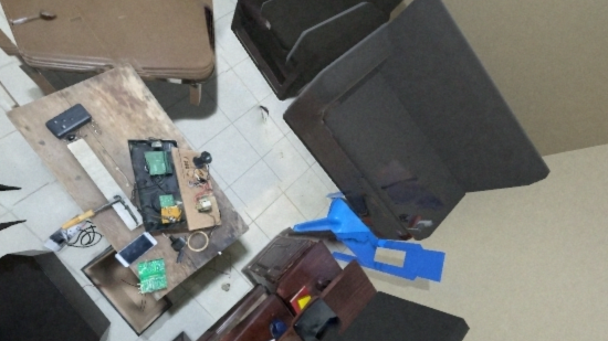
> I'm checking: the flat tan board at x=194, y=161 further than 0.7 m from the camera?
yes
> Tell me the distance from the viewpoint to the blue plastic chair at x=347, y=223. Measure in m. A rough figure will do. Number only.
1.55
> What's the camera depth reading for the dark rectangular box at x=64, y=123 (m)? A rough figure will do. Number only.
0.89
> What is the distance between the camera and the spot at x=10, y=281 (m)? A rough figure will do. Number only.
0.90
